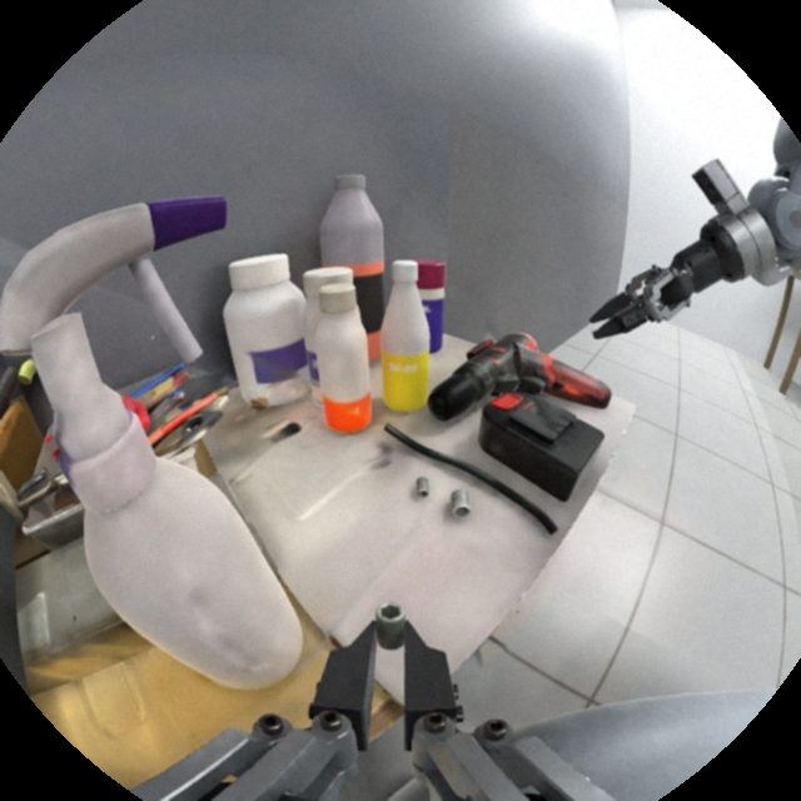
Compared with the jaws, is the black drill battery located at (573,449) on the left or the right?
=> right
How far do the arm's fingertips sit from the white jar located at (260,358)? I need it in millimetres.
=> 292
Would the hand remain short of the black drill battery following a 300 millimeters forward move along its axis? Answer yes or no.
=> no
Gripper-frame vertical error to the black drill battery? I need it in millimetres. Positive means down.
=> -66
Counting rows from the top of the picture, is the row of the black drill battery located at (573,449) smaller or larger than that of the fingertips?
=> smaller
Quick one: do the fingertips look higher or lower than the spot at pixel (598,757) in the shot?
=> higher
